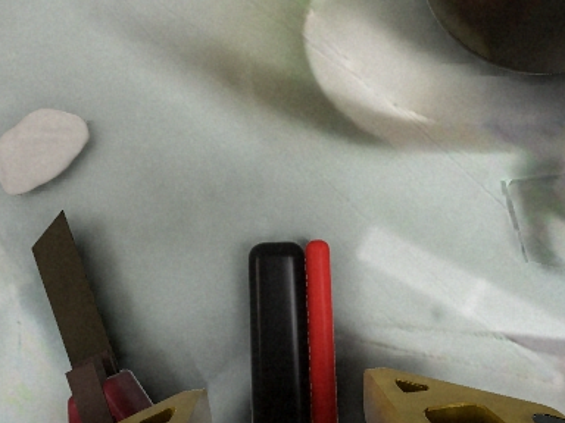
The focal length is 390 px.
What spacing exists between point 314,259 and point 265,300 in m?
0.015

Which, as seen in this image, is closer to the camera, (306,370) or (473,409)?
(473,409)

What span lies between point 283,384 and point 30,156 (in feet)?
0.280

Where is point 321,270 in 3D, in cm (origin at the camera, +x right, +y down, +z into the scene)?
(0.9, 1.4, 9.2)

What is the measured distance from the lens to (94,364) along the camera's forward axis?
0.091 m

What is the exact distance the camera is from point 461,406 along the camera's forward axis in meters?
0.068

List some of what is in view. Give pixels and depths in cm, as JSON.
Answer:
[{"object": "red utility knife", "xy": [100, 394], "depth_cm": 9.0}]

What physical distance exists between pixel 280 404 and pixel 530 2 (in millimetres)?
102

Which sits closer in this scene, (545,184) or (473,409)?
(473,409)

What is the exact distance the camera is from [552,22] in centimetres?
8.0

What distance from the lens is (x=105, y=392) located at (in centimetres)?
9.0

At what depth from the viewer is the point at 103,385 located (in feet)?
0.299

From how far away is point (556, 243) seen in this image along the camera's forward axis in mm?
93

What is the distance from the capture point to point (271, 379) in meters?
0.090

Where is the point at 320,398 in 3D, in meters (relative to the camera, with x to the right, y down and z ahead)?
(0.009, 0.042, 0.088)

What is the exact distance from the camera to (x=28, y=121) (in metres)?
0.108
